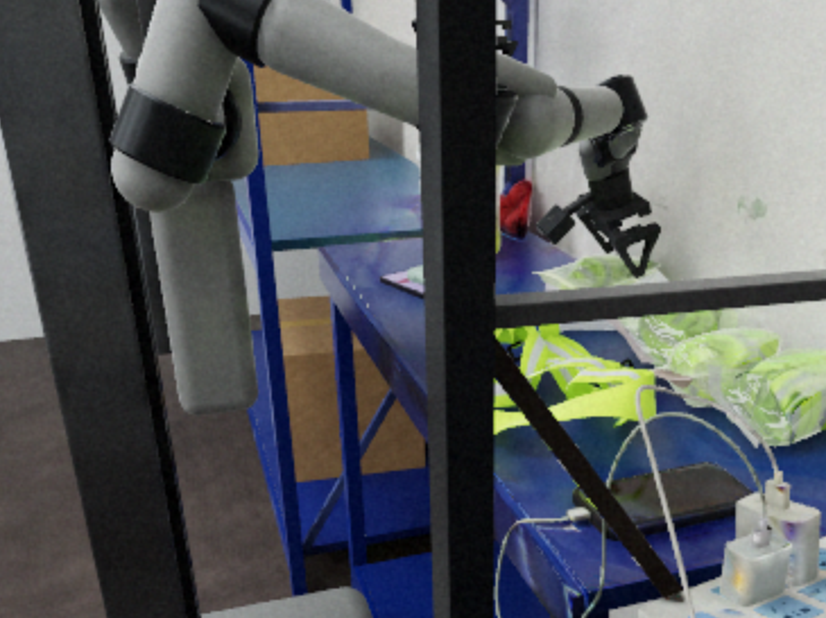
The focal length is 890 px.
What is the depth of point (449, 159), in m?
0.447
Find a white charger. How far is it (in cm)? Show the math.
Pixel: (786, 521)
Endpoints: (779, 471), (813, 579)
Apparent size = √((813 − 779)² + (579 − 471)²) = 113 px
Real size ≈ 8.1 cm
Depth = focal length × real size ÷ apparent size = 890 × 8.1 ÷ 113 = 63.8 cm
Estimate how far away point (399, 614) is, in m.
1.698
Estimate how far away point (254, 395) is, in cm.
109.5
